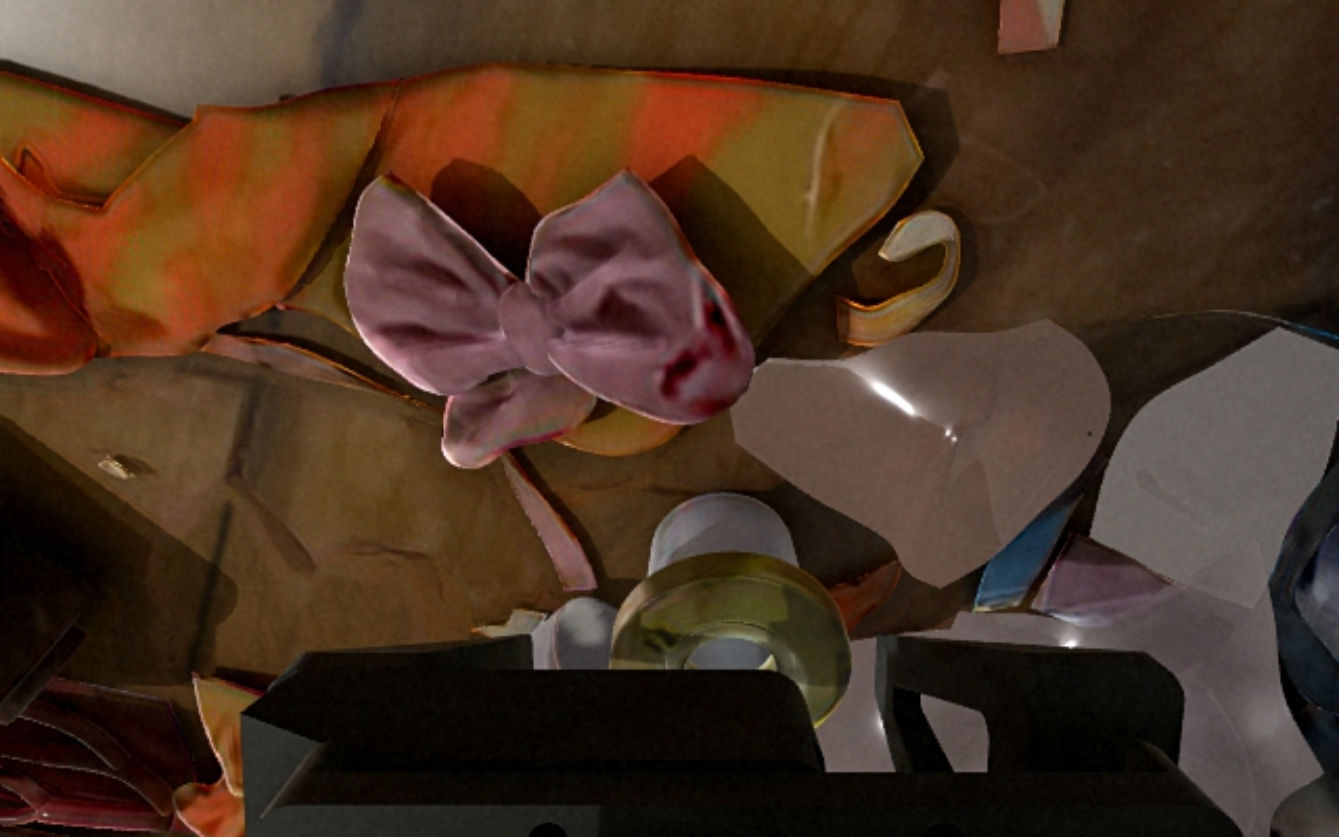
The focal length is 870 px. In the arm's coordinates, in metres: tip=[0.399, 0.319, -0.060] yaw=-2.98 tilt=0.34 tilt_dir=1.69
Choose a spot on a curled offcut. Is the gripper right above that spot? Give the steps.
Curled offcut: pixel (890, 312)
Spot straight below the gripper: (703, 634)
Gap right in the image ≈ 0.043 m
Gap up in the image ≈ 0.063 m
Image right, in the arm's axes = (cos(yaw), sin(yaw)) = (cos(-2.98), sin(-2.98)) = (-0.987, -0.161)
Image up, in the arm's axes = (-sin(yaw), cos(yaw)) = (0.161, -0.987)
Move = gap right × image right + gap up × image up = 0.043 × (-0.987, -0.161) + 0.063 × (0.161, -0.987) = (-0.032, -0.069) m
Goal = tip + move = (0.399, 0.319) + (-0.032, -0.069) = (0.367, 0.250) m
Length of the move = √((-0.032)² + (-0.069)²) = 0.076 m
Lined up (within 0.02 m)? 0.076 ≥ 0.02, so no
